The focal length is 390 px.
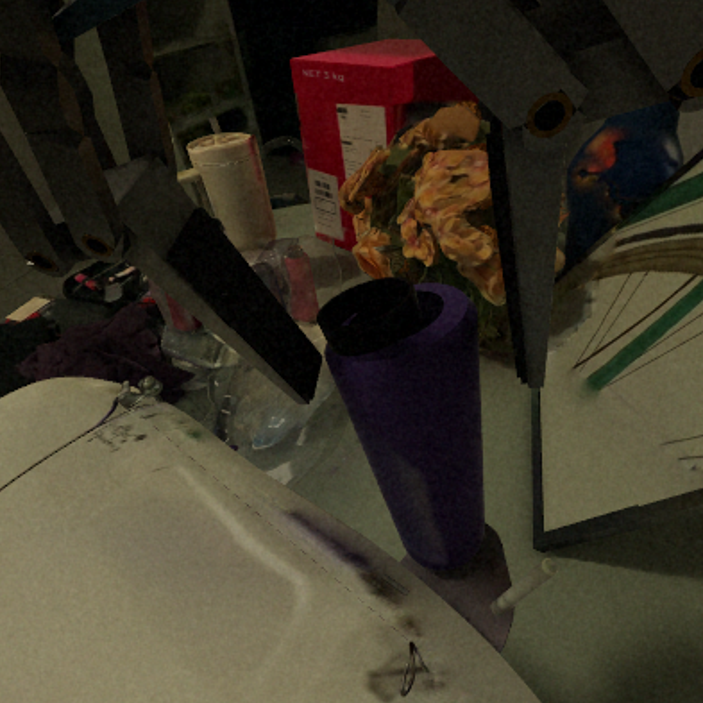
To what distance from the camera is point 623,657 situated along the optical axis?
13.10 inches

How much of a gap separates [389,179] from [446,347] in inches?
21.82

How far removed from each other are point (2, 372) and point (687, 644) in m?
0.914

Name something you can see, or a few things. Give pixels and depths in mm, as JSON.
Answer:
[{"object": "purple hollow cylinder", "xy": [401, 337], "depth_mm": 119}]

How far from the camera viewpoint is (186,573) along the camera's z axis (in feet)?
0.525

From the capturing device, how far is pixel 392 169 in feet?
1.992

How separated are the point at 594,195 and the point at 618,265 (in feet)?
0.447

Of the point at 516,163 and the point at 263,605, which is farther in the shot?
the point at 263,605

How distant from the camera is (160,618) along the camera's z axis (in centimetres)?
14.9

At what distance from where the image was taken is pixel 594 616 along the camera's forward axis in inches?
14.03

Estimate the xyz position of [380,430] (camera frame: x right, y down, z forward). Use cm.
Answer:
(1.0, 2.6, 13.0)

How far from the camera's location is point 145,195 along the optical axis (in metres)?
0.094

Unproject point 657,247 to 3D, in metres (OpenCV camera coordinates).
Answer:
(0.384, -0.131, 0.458)

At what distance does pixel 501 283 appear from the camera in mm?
468

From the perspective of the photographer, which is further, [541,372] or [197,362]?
[197,362]

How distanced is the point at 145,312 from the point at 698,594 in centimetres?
81.8

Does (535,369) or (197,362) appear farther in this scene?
(197,362)

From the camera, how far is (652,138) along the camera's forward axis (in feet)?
1.689
